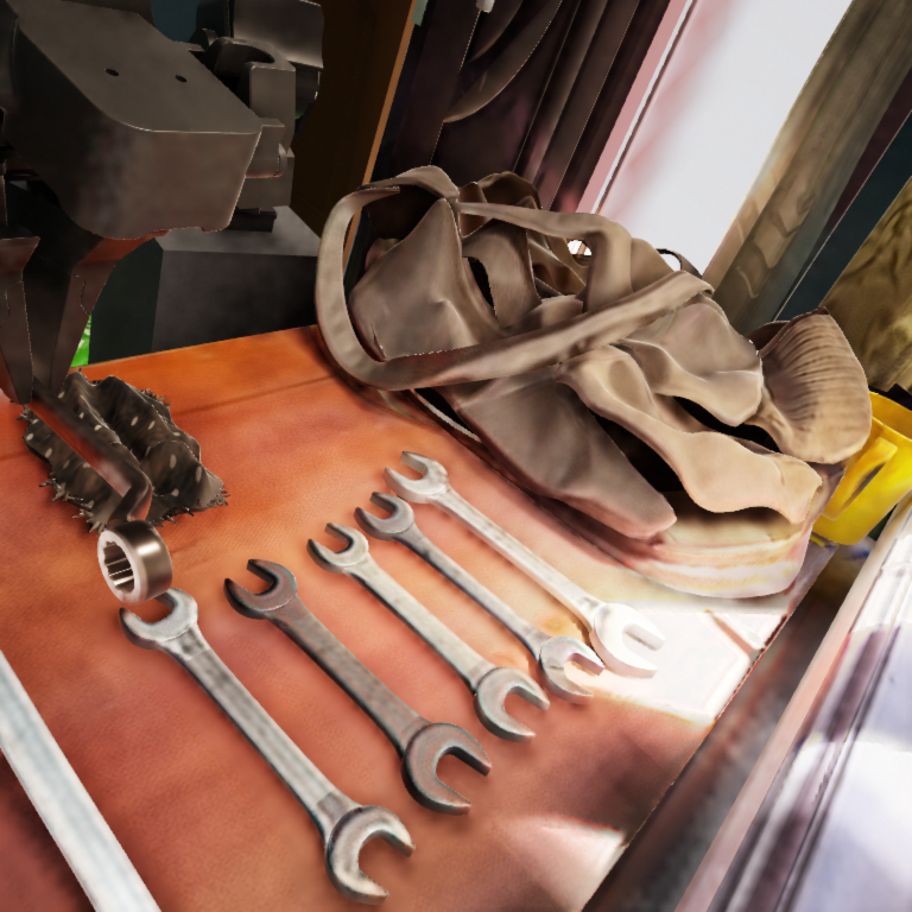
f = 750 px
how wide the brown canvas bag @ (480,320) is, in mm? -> ~164 mm
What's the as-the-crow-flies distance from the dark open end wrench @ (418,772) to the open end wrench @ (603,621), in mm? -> ~127 mm
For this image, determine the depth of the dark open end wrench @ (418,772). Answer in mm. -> ~263 mm
